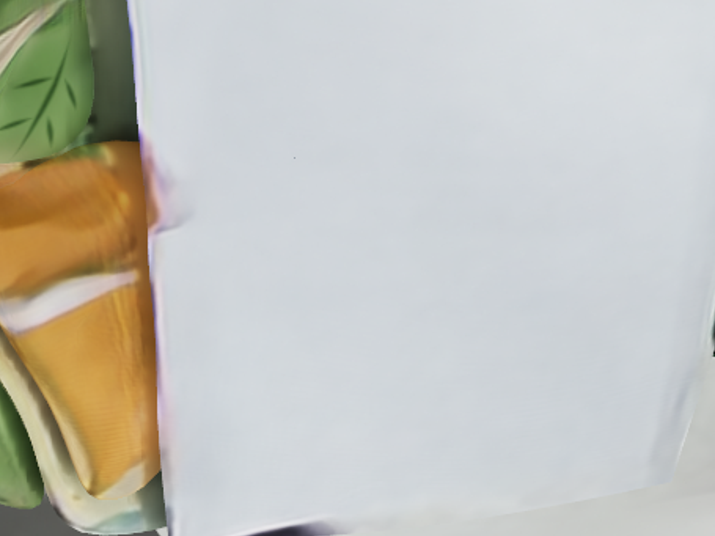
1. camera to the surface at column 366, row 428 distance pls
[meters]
Somewhere near 0.559 m.
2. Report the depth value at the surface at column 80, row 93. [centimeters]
The depth is 47.5 cm.
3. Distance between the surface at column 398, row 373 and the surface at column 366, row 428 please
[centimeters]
The distance is about 3.2 cm.
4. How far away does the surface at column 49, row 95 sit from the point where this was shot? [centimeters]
47.0 cm, roughly.
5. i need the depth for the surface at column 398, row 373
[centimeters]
Roughly 54.1 cm.
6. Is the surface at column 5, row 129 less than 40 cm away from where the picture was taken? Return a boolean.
false
